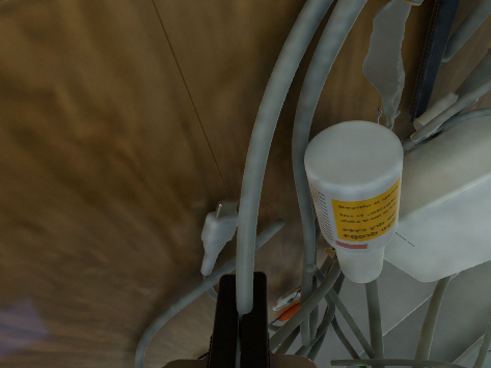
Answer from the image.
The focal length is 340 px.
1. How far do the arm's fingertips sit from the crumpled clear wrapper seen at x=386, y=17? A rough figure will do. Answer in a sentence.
The separation between the fingertips and the crumpled clear wrapper seen at x=386, y=17 measures 3 inches.
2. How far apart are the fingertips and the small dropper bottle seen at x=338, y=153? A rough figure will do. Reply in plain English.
Distance from the fingertips to the small dropper bottle seen at x=338, y=153: 2 inches.
